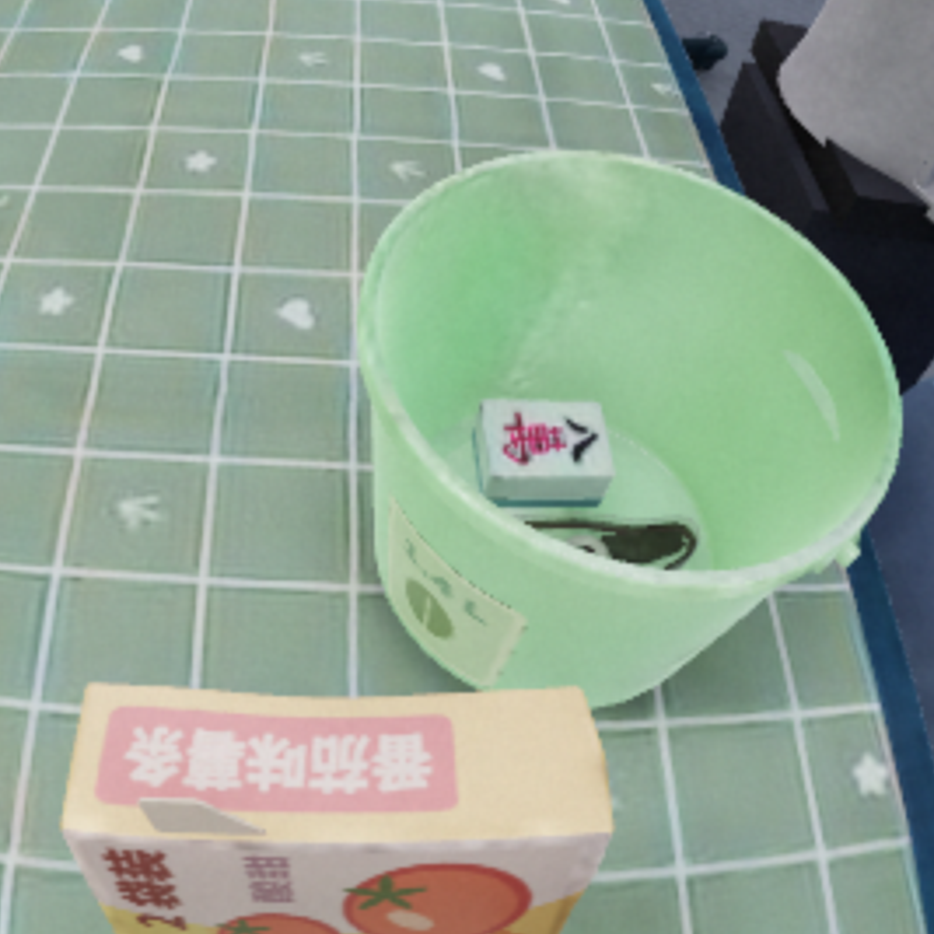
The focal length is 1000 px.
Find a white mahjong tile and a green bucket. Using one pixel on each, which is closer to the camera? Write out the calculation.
White mahjong tile: pixel (508, 446), depth ≈ 33.1 cm
Green bucket: pixel (799, 432), depth ≈ 28.9 cm
Depths: 28.9 < 33.1
Closer: green bucket
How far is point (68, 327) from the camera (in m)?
0.38
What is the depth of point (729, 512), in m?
0.33
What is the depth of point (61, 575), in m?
0.31
